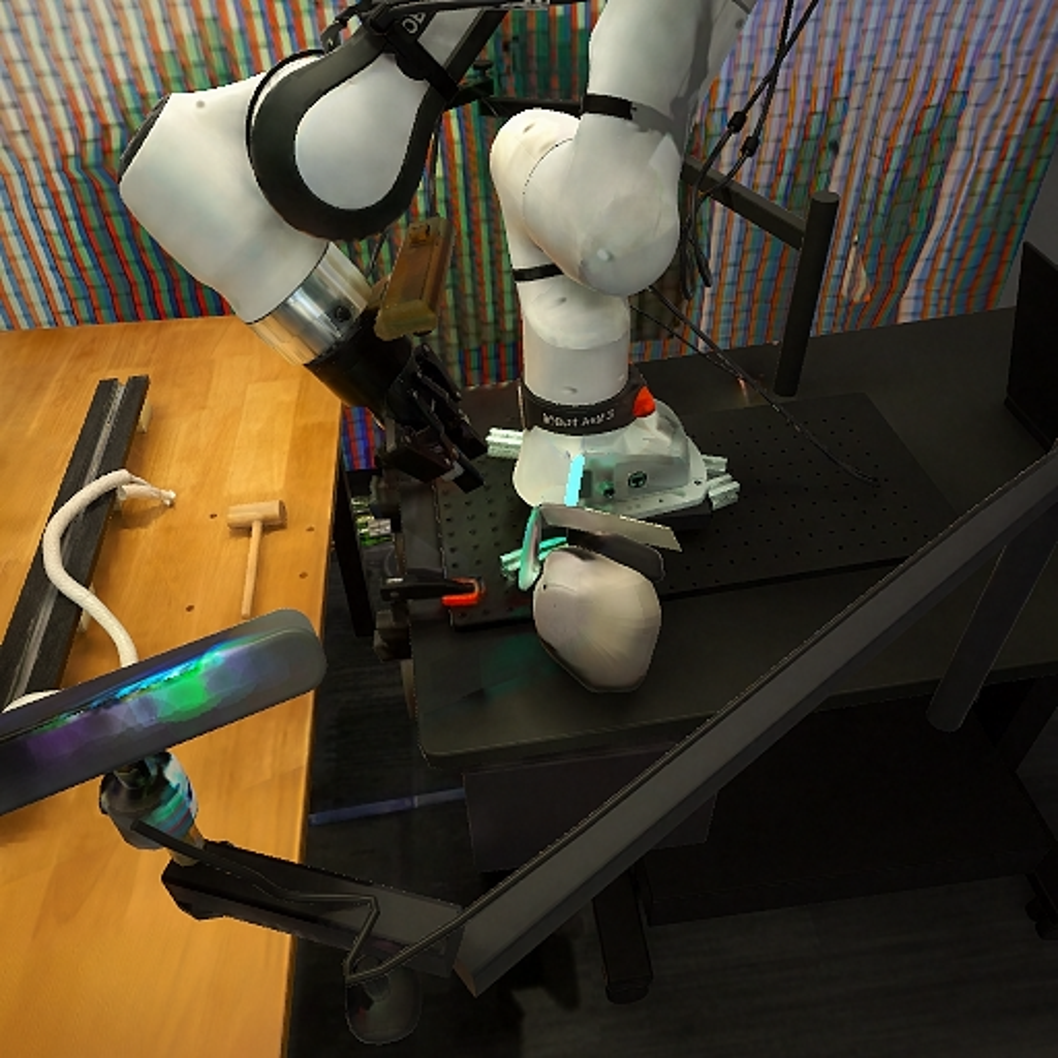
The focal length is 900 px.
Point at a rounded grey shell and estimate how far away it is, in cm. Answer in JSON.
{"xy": [596, 573], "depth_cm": 80.3}
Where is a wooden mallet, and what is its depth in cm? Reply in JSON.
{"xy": [257, 511], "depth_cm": 111.1}
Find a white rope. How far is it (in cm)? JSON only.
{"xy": [94, 488], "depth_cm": 107.5}
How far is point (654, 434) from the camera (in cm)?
97.4
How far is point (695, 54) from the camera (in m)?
0.724
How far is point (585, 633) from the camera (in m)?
0.802
